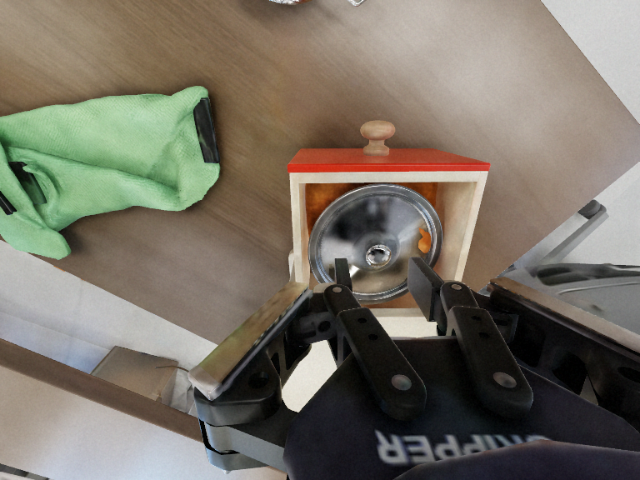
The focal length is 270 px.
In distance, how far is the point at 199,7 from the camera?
19.9cm

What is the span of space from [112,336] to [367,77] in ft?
5.296

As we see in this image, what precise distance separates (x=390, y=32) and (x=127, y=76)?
20.9 cm

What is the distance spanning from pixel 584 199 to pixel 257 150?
1.021ft

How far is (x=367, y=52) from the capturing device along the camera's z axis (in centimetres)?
20.9

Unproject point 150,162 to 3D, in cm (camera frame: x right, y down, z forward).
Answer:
(-14.9, -6.8, 23.9)

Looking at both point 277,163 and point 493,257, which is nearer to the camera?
point 277,163

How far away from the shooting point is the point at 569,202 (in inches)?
10.25

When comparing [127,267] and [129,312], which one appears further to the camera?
[129,312]

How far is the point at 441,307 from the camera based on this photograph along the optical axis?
12.4 centimetres

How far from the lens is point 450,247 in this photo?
18.8cm

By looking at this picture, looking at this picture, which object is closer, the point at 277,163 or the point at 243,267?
the point at 277,163

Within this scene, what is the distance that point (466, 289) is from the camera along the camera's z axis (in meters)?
0.117

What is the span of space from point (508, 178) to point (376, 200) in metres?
0.154

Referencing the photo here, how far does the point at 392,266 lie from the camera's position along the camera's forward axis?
20.6 centimetres

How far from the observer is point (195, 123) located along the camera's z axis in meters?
0.225

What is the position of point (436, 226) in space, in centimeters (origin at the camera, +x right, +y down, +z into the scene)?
(8.3, -1.0, 19.3)
